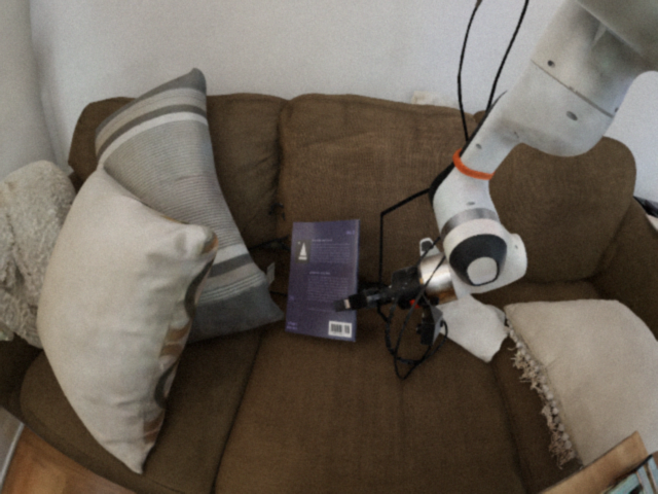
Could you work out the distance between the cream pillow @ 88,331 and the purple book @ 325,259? ~17.7 in
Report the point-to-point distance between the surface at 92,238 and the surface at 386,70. I'd say 34.8 in.
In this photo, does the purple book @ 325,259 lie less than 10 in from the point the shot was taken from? No.
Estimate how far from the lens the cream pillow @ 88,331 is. The depth is 13.4 in.
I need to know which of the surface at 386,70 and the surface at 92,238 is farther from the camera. The surface at 386,70 is further.
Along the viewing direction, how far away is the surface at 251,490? Looks like 14.4 in.
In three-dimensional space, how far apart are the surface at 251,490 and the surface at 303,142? I get 27.9 in.
